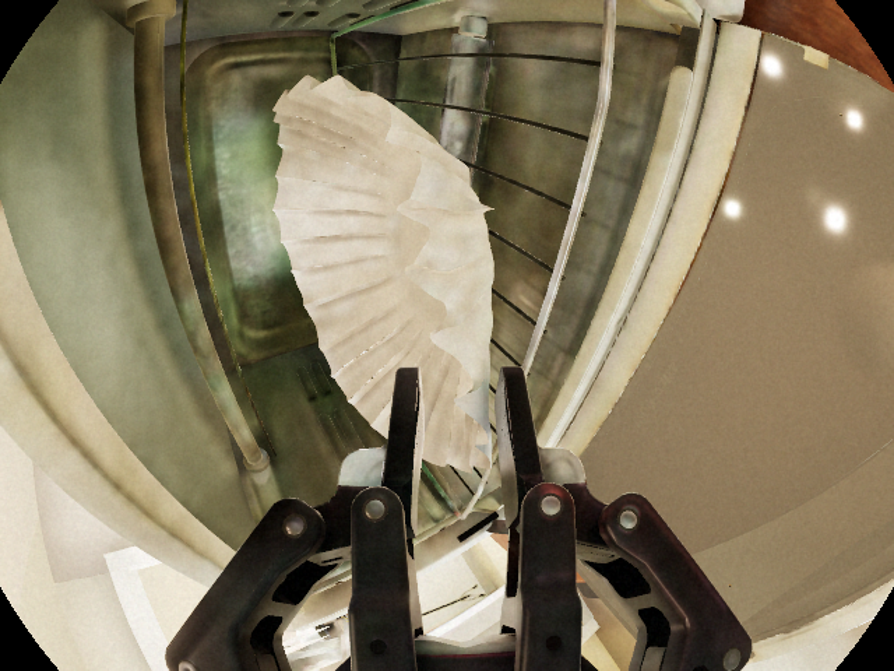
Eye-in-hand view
Input: How should I move, left or right, to get my gripper in line with the oven rack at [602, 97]? Return JSON.
Output: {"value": "right"}
Input: Along the line the hand is pointing, how far ahead of the fingertips does the oven rack lie (metres)? Return JSON.
Output: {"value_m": 0.019}
Input: how far left or right do the fingers have to go to be in line with pixel [553, 332]
In metres, please. Return JSON. Positive means right.
Output: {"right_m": 0.049}
Input: How far away along the pointing direction is pixel [347, 227] from the gripper fingertips (metres)? Return JSON.
Output: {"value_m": 0.101}
Input: Looking at the image, how far left or right of the fingertips is pixel [347, 227] (metres)? Return JSON. Positive means right.
Output: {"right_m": -0.057}
Input: Does pixel [206, 42] sit on the left-hand side of the gripper in this picture? Return JSON.
Output: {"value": true}
Input: Tell me the along-axis distance from the gripper's tips to pixel [553, 332]. In metres, please. Return JSON.
Output: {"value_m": 0.053}
Input: What's the approach-axis offset to pixel [206, 42] from the fingertips (metres)? Return JSON.
Output: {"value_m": 0.143}
